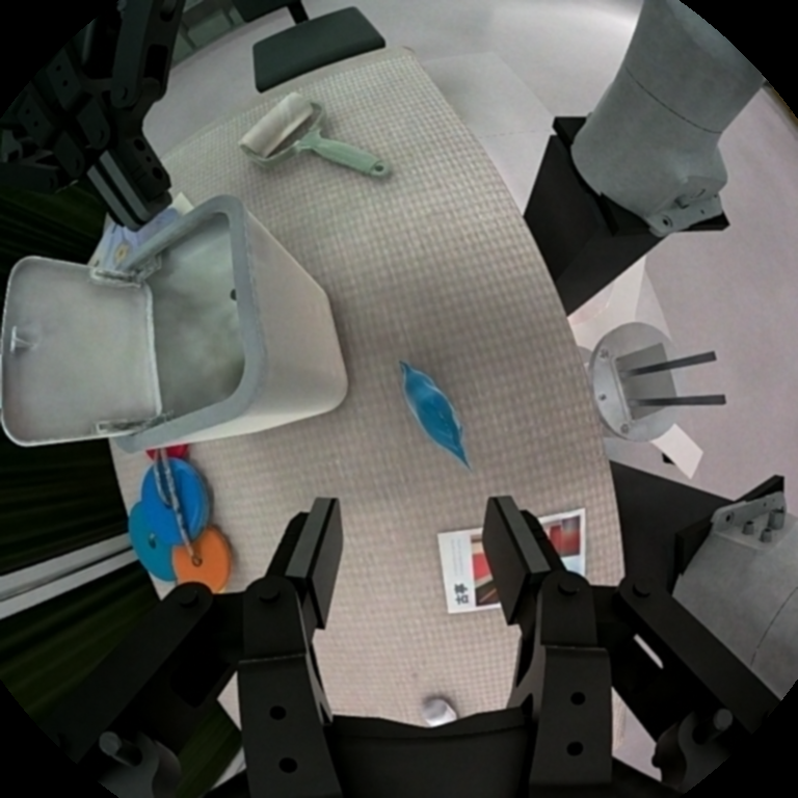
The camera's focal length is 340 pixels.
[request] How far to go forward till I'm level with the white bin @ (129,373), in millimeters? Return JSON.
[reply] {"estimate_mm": 86}
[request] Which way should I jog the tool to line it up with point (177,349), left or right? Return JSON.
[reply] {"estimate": "left"}
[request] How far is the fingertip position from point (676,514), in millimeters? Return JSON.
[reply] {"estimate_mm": 433}
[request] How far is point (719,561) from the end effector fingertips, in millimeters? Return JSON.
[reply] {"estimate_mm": 362}
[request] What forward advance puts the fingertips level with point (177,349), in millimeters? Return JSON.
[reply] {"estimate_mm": 170}
